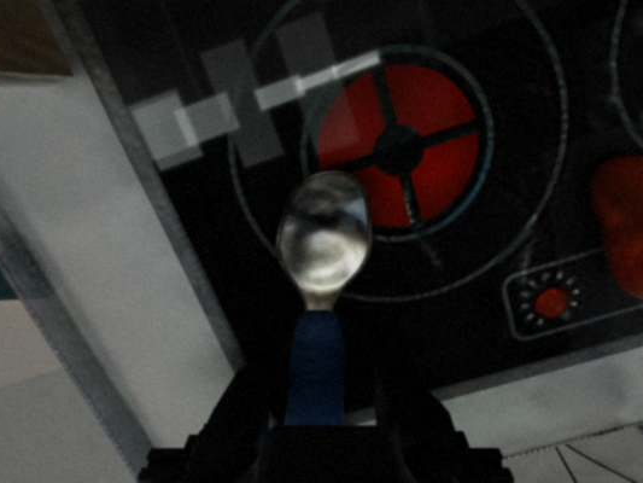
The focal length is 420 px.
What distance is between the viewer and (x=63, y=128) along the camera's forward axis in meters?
0.133

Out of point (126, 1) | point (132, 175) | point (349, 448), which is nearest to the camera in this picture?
point (349, 448)

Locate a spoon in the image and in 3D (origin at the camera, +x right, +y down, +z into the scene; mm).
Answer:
(316, 262), at (-2, 7, 143)

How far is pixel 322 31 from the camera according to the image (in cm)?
12.2

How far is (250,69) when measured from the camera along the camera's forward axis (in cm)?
12.5

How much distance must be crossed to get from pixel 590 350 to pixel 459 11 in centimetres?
13.1

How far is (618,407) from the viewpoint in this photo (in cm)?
17.7

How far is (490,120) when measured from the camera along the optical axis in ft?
0.432

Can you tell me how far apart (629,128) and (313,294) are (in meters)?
0.114

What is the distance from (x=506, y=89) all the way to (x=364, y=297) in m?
0.081

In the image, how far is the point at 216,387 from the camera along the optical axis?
16.8 centimetres

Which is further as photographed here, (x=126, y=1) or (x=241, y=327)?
(x=241, y=327)

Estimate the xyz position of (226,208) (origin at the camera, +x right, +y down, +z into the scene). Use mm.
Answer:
(-32, -11, 139)

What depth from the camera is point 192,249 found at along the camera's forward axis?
14.3 centimetres

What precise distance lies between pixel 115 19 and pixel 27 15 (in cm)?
2.2

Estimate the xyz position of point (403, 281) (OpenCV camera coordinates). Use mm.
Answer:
(29, 14, 150)

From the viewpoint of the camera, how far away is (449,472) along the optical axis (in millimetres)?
100

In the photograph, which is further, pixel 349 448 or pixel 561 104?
pixel 561 104
